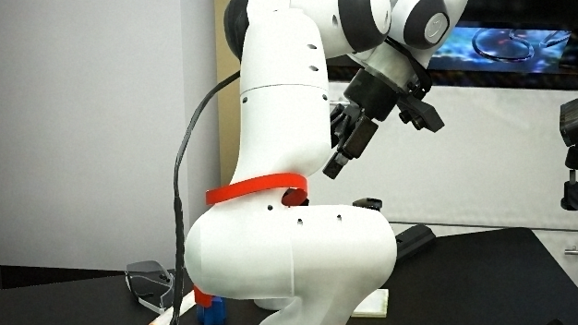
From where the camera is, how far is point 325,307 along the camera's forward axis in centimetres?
251.7

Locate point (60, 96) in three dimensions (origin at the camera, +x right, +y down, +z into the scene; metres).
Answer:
(-0.532, -0.154, 4.867)

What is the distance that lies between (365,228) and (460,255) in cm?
85.5

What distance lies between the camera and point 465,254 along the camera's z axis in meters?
3.34

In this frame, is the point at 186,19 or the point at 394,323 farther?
the point at 186,19

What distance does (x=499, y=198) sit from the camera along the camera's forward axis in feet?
14.96

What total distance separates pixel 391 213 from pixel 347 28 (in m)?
2.02

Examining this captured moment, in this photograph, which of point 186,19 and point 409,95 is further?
point 186,19

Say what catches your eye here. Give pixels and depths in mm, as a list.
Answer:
- clear safety glasses [138,268]: 3285 mm
- dark slab [417,239]: 3355 mm

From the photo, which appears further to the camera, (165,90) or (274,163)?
(165,90)

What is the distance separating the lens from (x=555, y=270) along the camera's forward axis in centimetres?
327.1

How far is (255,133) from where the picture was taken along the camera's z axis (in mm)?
2535

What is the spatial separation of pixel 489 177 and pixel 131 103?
87.3 cm

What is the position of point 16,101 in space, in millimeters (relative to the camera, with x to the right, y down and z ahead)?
(-638, -143, 4889)

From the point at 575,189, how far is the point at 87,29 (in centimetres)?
204.9

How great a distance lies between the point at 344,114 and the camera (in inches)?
123.45

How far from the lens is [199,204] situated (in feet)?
16.62

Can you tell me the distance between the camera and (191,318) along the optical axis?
3.16 m
